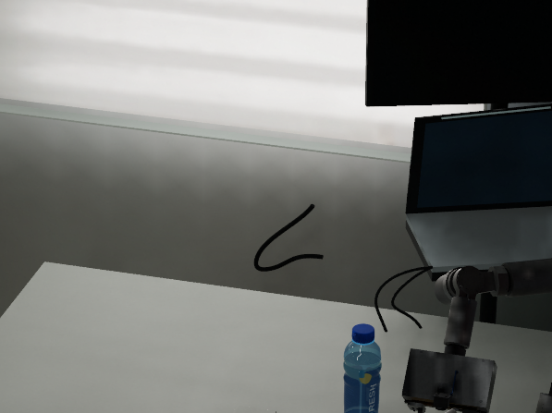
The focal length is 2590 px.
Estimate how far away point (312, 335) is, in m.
5.113
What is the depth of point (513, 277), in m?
4.408
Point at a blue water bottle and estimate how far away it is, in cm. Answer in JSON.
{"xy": [356, 360], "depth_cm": 469.8}
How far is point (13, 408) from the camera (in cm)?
487.3
